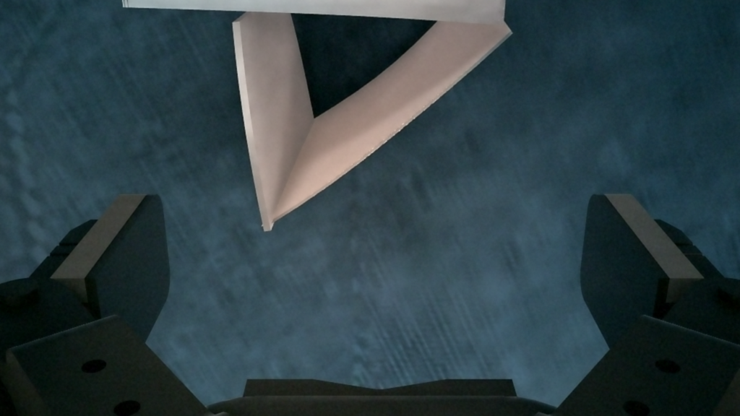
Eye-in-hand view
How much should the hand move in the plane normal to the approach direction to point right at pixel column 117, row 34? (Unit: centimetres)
Shift it 6.0 centimeters to the left and 3.2 centimeters up.

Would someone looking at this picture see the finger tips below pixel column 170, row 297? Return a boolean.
False.

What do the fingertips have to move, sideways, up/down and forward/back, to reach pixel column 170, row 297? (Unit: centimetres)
5.5 centimeters to the left, 3.9 centimeters down and 4.2 centimeters forward to reach pixel column 170, row 297.

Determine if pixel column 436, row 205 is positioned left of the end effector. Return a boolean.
false

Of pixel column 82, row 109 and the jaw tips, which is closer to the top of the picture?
Pixel column 82, row 109 is closer to the top edge than the jaw tips.

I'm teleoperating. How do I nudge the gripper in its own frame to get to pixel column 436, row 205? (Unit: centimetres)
The hand-frame displacement from the fingertips to pixel column 436, row 205 is 1.6 centimeters to the right, 1.1 centimeters down and 4.0 centimeters forward.

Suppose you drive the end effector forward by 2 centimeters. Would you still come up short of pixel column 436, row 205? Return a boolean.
true

